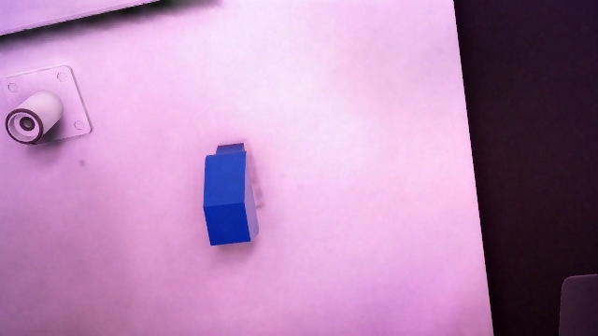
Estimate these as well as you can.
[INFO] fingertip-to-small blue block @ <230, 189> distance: 5.1 cm.
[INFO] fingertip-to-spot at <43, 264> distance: 10.4 cm.
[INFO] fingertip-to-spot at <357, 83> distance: 7.6 cm.
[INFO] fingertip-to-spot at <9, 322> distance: 11.9 cm.
